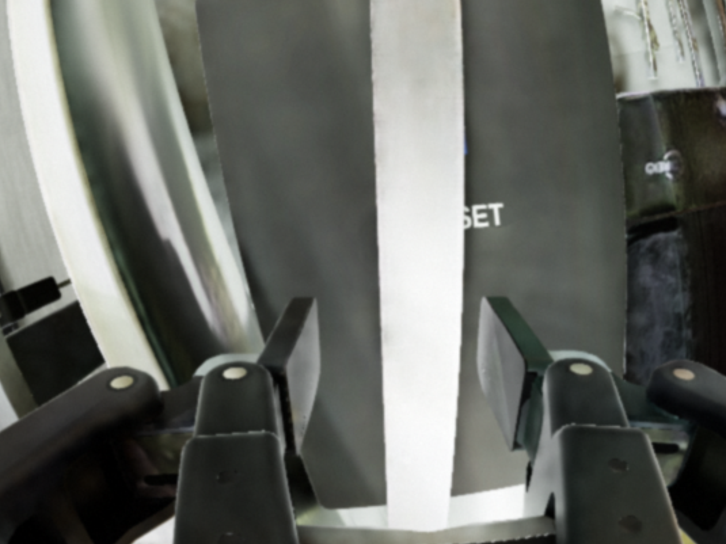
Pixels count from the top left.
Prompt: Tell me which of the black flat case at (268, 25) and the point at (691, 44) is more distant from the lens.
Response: the point at (691, 44)

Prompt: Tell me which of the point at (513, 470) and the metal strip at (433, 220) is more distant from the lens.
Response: the point at (513, 470)

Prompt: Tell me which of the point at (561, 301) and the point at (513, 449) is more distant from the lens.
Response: the point at (561, 301)

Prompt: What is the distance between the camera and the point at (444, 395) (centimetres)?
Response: 15 centimeters

